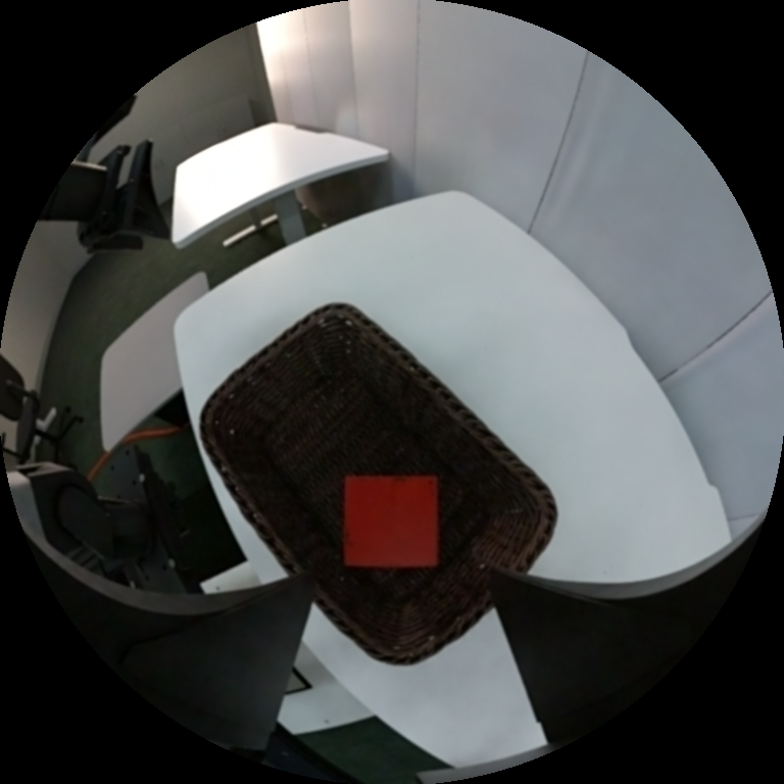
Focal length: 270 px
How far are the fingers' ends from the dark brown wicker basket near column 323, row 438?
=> ~17.8 cm
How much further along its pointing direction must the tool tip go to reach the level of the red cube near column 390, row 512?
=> ~4.3 cm
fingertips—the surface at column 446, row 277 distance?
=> ~40.7 cm
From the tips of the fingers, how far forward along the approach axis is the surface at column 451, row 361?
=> ~26.8 cm
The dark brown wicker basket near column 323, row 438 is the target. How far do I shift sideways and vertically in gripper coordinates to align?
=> Left 7.1 cm, then down 1.3 cm
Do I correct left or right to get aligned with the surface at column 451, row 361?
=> Right
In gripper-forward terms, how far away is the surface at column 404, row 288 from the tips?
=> ~34.7 cm
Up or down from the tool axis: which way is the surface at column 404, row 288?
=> Up
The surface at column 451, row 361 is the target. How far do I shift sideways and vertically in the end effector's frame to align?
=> Right 7.1 cm, then up 4.3 cm
